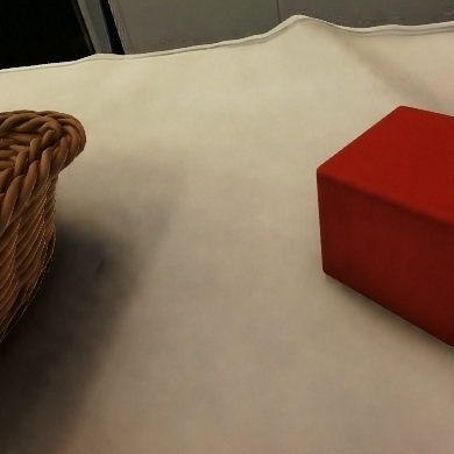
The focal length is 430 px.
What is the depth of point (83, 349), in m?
0.162
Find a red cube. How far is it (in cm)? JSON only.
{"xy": [439, 257], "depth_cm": 11.8}
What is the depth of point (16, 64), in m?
2.020
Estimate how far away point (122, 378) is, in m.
0.149
